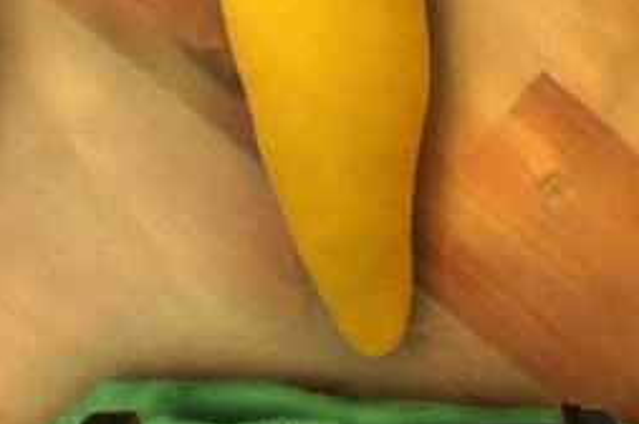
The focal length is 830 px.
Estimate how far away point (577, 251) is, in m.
0.20
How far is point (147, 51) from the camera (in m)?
0.19
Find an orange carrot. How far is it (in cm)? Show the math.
Pixel: (322, 18)
Edge pixels: (235, 61), (423, 11)
Size in the image = sqrt((423 - 235)^2 + (61 - 11)^2) = 195 px
True size: about 4.0 cm
Distance = focal length * true size / size in the image = 830 * 4.0 / 195 = 17.0 cm
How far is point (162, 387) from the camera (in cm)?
19.6
